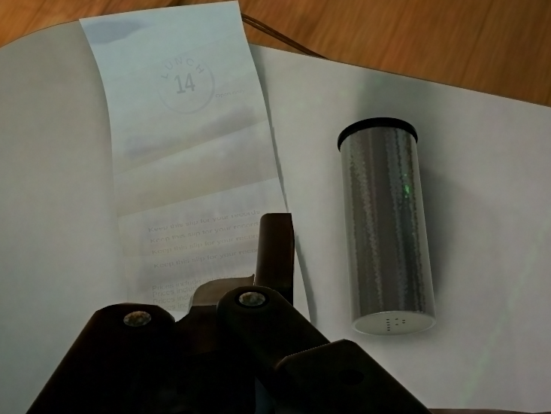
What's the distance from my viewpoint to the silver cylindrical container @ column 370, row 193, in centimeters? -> Roughly 28.1 cm.
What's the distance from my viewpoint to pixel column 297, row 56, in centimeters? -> Roughly 35.7 cm.
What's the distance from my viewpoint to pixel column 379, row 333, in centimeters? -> Roughly 28.3 cm.
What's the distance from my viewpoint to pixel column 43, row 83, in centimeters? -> Roughly 37.8 cm.
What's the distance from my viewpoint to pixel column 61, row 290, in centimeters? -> Roughly 32.2 cm.
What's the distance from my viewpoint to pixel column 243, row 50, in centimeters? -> Roughly 35.4 cm.
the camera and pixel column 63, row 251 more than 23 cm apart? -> Yes.
